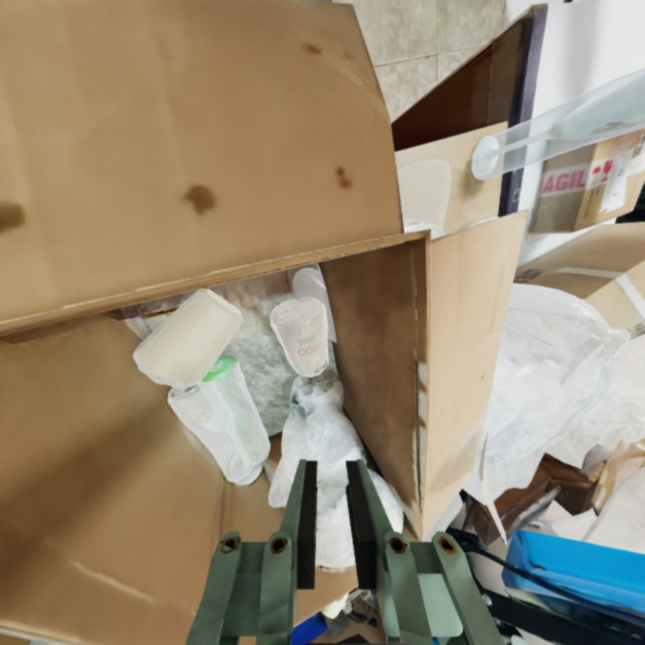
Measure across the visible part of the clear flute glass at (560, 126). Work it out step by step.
True span ≈ 6.1 cm
Opposite edges: (554, 107), (569, 151)
Span in the image = sqrt((569 - 554)^2 + (151 - 107)^2) = 46 px
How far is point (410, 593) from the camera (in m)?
0.07
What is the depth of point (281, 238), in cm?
8.9
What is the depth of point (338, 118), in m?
0.09
